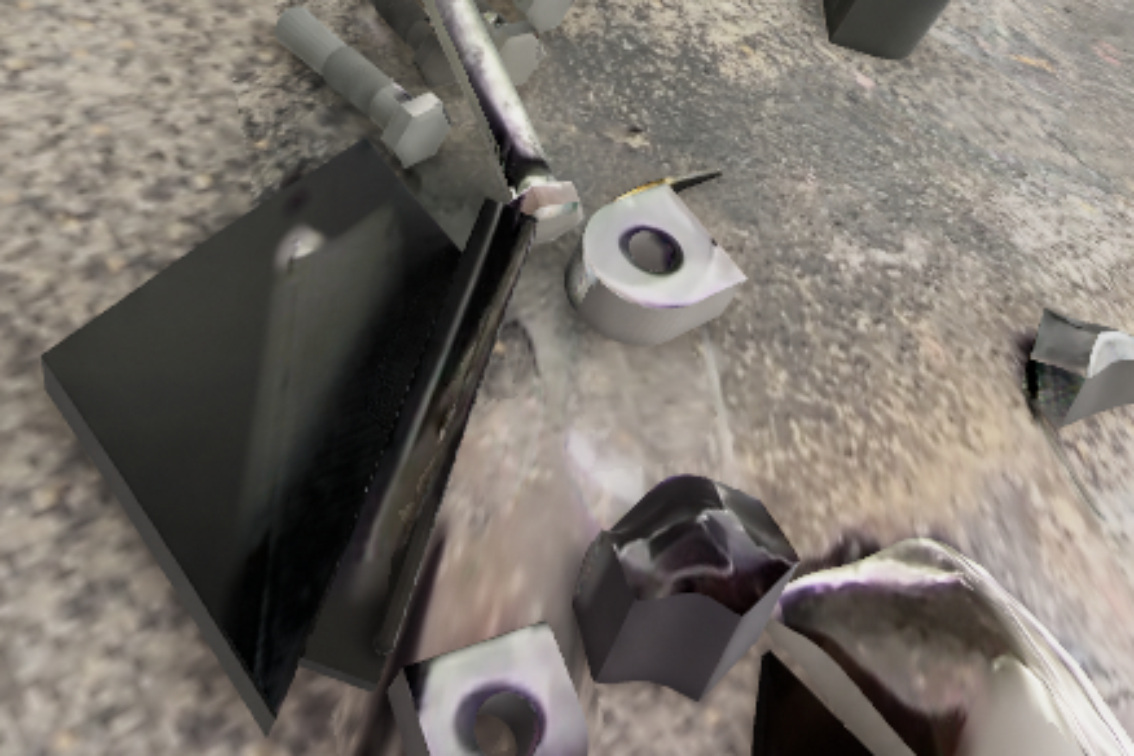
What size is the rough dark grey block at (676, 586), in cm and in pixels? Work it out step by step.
True size ≈ 17.9 cm
Edge pixels: (626, 683), (729, 487)
Apparent size = √((729 − 626)² + (683 − 487)²) = 221 px
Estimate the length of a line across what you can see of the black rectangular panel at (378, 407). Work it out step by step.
True size ≈ 29.1 cm
Edge pixels: (151, 553), (502, 328)
Apparent size = √((502 − 151)² + (553 − 328)²) = 417 px
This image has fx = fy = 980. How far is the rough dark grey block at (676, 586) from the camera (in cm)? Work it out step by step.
Depth = focal length × true size ÷ apparent size = 980 × 17.9 ÷ 221 = 79.4 cm
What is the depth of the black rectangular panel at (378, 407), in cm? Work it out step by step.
Depth = focal length × true size ÷ apparent size = 980 × 29.1 ÷ 417 = 68.4 cm
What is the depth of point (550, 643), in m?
0.71
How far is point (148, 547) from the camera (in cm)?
69.3
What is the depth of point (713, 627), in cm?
74.0
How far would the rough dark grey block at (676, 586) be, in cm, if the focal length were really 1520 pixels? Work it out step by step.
Depth = focal length × true size ÷ apparent size = 1520 × 17.9 ÷ 221 = 123.1 cm
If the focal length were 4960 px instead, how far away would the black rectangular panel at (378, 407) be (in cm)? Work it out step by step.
Depth = focal length × true size ÷ apparent size = 4960 × 29.1 ÷ 417 = 346.1 cm
